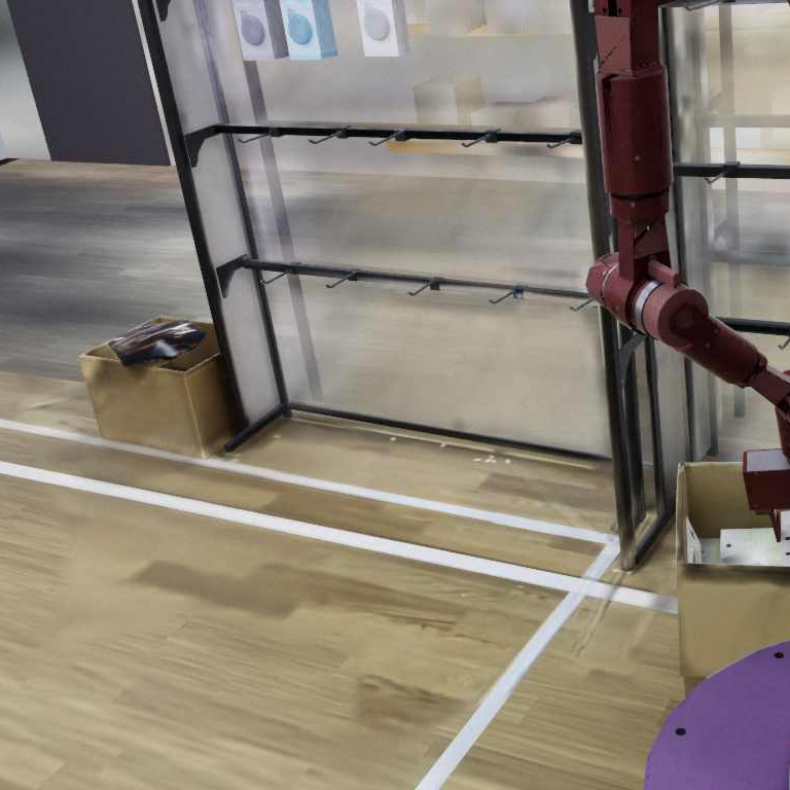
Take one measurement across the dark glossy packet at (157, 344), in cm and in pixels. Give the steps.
True size ≈ 20.8 cm
Edges: (116, 355), (206, 332)
Size in pixels = √((206 − 116)² + (355 − 332)²) = 93 px
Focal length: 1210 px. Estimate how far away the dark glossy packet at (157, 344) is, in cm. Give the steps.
Depth = focal length × true size / size in pixels = 1210 × 20.8 / 93 = 270.6 cm
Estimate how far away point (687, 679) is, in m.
1.765
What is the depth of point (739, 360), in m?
1.489
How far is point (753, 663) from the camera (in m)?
1.449
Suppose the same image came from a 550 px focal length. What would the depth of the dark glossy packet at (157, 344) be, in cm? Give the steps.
Depth = focal length × true size / size in pixels = 550 × 20.8 / 93 = 123.0 cm
